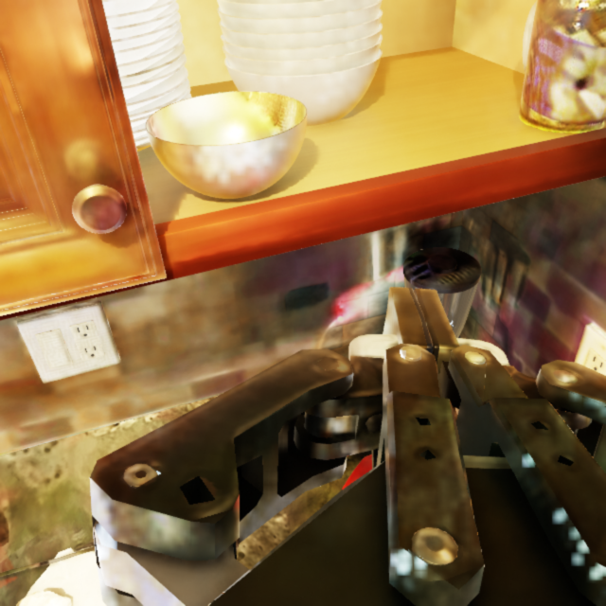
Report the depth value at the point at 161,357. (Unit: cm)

It's 94cm away.

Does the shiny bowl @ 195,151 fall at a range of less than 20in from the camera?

yes

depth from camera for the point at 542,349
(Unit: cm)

The camera is 86cm from the point at 542,349.

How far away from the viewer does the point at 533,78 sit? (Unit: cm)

Estimated at 51cm.

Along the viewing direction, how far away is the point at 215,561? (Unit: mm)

84mm from the camera.

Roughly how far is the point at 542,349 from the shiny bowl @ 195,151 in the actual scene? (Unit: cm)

Just about 66cm.

